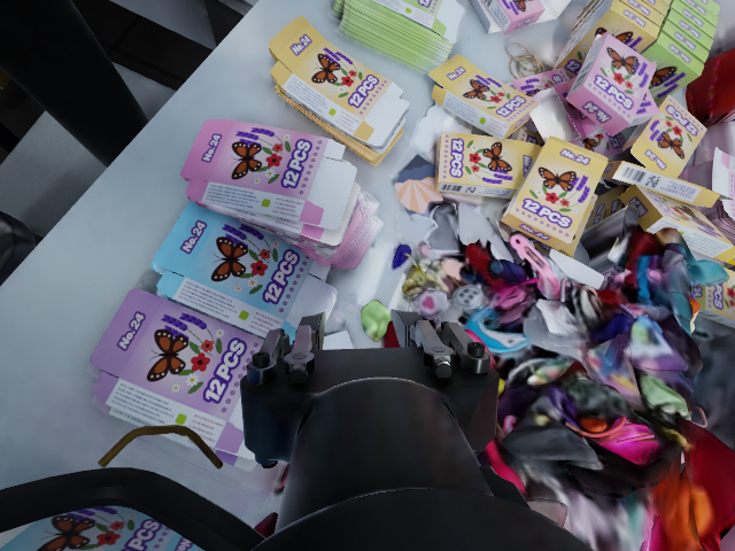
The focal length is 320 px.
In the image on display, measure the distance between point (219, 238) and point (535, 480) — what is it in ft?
0.991

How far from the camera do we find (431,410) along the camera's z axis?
0.260ft

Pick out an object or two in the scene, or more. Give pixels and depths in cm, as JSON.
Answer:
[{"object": "upright green box", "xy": [687, 29], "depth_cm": 39.9}, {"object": "upright yellow box", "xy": [652, 13], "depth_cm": 39.2}]

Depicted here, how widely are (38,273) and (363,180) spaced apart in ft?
1.035

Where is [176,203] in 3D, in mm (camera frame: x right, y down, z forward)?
(-189, -71, 316)

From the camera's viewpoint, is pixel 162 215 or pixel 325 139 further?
pixel 162 215

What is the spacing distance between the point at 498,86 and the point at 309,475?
1.500 feet

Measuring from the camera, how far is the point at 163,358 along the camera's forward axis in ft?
0.808

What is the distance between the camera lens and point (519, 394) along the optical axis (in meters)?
0.266

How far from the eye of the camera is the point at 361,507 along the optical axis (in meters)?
0.040

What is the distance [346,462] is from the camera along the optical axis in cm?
6.1

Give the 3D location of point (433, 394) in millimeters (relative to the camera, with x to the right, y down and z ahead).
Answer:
(18, 33, 91)

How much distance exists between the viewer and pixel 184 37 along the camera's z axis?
1159mm

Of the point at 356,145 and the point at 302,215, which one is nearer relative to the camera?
the point at 302,215

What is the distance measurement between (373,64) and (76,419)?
474 millimetres

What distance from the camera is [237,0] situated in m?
0.606

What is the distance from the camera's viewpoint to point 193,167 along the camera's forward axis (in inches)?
11.00

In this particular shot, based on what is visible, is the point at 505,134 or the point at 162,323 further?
the point at 505,134
